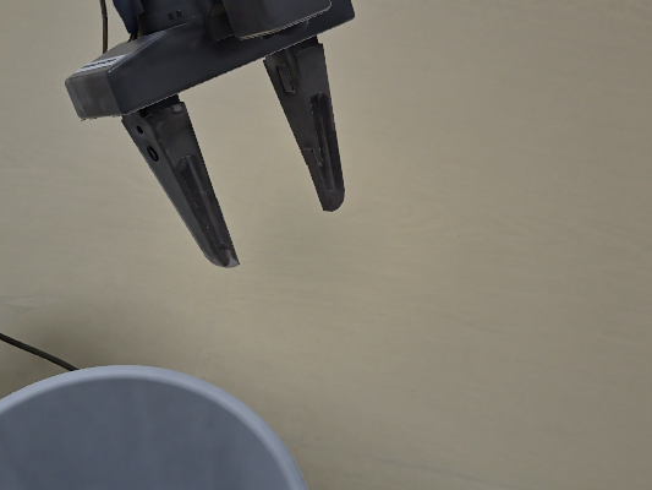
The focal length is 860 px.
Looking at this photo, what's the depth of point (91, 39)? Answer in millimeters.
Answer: 1082 millimetres
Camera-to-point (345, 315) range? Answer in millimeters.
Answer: 819 millimetres
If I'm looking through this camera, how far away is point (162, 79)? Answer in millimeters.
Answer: 323 millimetres
